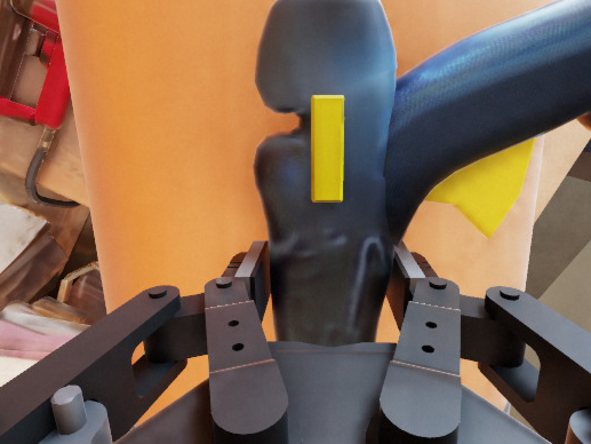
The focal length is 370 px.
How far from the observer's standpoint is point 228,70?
0.17m

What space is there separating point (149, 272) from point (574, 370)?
8.23 inches

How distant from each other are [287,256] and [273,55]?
65 mm

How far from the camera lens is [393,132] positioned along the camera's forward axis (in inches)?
4.54

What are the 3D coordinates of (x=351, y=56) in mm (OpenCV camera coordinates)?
(17, -49, 108)

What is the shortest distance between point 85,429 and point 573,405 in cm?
10.0

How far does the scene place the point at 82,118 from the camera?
0.24 m

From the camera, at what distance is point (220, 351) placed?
3.04 inches

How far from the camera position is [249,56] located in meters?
0.17

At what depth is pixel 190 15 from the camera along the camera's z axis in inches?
6.68

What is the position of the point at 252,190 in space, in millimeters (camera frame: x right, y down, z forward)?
(-21, -16, 187)

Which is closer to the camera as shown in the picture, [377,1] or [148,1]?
[377,1]

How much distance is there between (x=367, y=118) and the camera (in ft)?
0.37

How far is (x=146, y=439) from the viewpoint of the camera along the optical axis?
65 mm

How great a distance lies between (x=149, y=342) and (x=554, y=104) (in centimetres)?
14.3

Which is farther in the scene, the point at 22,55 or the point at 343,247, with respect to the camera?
the point at 22,55

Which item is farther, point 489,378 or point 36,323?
point 36,323
